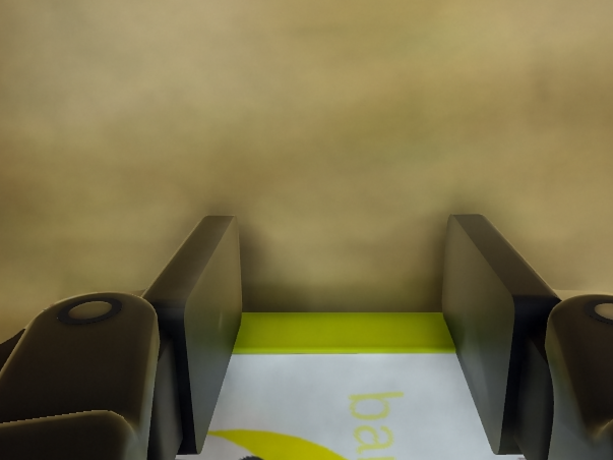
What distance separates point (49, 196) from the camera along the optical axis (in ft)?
0.334

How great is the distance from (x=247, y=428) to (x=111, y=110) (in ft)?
0.202

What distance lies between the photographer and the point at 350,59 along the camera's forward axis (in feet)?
0.296

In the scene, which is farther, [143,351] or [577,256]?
[577,256]

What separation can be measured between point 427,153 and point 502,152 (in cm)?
1.3

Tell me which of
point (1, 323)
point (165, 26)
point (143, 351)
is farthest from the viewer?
point (1, 323)

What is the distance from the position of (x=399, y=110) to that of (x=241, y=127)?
2.8 centimetres

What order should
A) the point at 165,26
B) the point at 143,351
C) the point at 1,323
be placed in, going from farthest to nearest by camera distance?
1. the point at 1,323
2. the point at 165,26
3. the point at 143,351

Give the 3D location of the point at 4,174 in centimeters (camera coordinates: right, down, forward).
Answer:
(-5.5, -1.0, 10.1)

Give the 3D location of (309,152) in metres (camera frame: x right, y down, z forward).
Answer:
(0.001, -0.014, 0.096)

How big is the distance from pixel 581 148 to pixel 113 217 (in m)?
0.085

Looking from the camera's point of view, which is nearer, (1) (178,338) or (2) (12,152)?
(1) (178,338)

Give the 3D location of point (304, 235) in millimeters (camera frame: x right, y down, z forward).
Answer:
(0, 1, 101)

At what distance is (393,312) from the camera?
10.4 centimetres

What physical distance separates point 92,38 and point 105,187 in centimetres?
2.6

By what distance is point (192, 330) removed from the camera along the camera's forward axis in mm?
65

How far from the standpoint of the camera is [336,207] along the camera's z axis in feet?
0.323

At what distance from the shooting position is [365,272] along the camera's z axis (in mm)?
102

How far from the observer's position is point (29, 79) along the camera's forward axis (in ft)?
0.312

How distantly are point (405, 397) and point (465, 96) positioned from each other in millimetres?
53

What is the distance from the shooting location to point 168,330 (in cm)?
6.2

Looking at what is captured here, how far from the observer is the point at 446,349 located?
91 mm

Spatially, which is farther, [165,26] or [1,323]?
[1,323]
